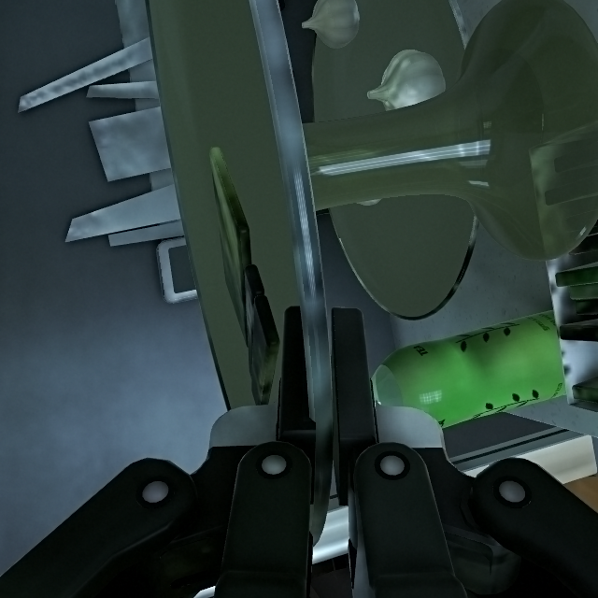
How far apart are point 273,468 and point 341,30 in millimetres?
496

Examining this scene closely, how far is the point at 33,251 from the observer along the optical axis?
771 millimetres

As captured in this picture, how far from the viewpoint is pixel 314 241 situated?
0.337ft

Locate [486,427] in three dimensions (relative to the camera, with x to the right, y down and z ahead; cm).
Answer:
(26.3, 18.0, 93.0)

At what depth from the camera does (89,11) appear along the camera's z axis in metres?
0.789

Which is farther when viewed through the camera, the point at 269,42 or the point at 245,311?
the point at 245,311

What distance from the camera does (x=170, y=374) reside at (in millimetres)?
813

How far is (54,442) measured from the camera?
777 mm

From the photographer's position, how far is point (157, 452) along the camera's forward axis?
2.652 feet

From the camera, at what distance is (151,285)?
80.7cm

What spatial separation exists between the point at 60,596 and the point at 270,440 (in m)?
0.041

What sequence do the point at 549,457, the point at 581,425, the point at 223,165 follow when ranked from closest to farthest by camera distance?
the point at 223,165 < the point at 581,425 < the point at 549,457

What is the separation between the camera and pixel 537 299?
0.573 m

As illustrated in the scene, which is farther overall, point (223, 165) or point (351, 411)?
point (223, 165)

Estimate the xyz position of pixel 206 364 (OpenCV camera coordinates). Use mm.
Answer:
(-115, 82, 825)

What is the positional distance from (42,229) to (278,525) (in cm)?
74.7

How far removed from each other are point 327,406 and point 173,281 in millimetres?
687
